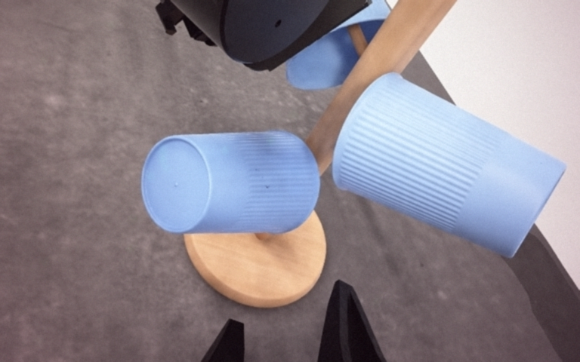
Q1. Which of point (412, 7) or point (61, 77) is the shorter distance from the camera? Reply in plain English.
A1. Of point (412, 7) and point (61, 77), the shallower in depth is point (412, 7).

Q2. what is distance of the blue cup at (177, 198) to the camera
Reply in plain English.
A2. The blue cup at (177, 198) has a depth from the camera of 244 millimeters.

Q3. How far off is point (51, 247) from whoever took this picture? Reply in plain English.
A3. In camera coordinates, point (51, 247) has a depth of 345 millimeters.

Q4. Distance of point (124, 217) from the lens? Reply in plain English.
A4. Along the camera's viewing axis, point (124, 217) is 388 millimeters out.

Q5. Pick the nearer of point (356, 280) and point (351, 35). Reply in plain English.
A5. Of point (356, 280) and point (351, 35), nearest the camera position is point (351, 35).

